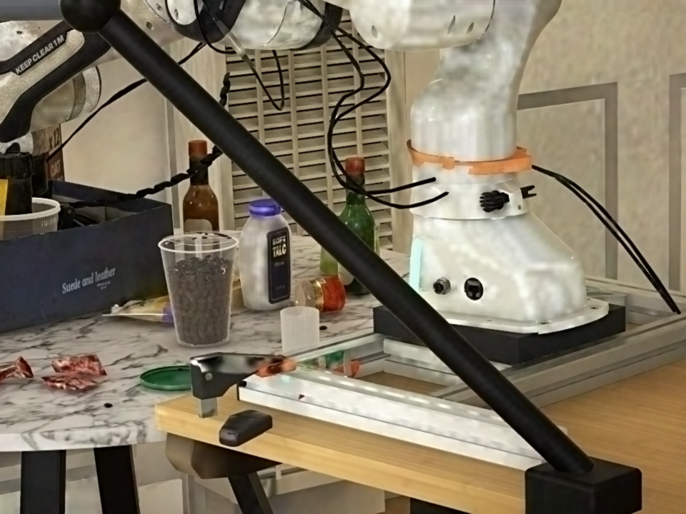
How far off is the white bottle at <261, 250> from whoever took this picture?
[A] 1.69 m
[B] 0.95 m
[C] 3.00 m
C

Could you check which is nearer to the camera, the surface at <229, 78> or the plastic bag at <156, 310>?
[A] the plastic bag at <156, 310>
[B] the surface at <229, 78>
A

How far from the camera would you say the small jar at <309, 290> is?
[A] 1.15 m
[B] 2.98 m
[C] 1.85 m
B

